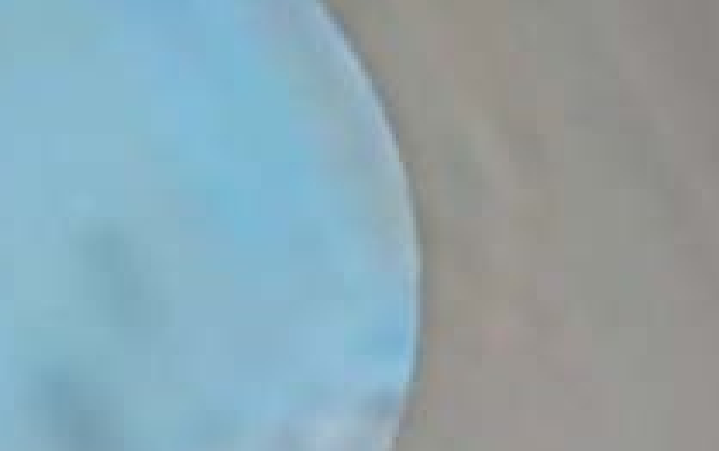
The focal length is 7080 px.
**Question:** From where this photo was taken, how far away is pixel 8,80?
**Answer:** around 60.5 centimetres

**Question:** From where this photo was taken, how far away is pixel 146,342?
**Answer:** around 60.2 centimetres

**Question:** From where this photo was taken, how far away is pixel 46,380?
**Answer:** around 60.1 centimetres

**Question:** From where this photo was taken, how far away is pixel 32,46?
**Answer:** around 60.5 centimetres

